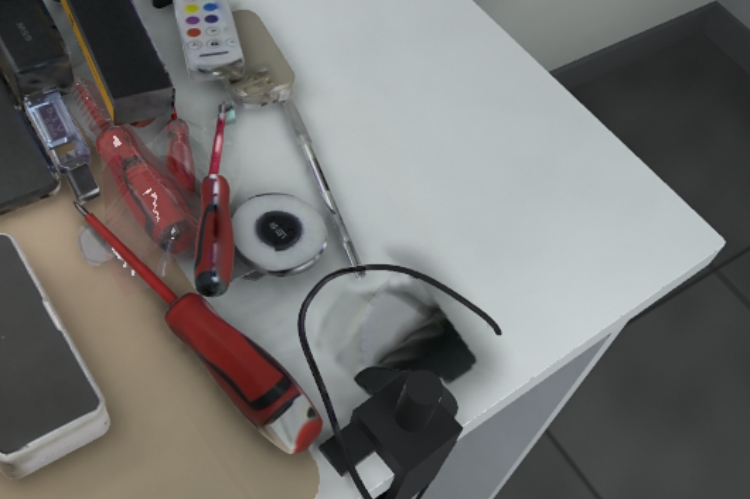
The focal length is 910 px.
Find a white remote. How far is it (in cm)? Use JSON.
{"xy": [221, 47], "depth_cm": 62.2}
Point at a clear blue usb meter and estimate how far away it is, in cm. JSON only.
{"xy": [53, 115], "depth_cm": 58.7}
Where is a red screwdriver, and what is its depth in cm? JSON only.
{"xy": [255, 369], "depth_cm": 49.1}
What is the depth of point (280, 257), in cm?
53.9
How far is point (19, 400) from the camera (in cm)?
46.0
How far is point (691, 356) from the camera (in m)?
1.448
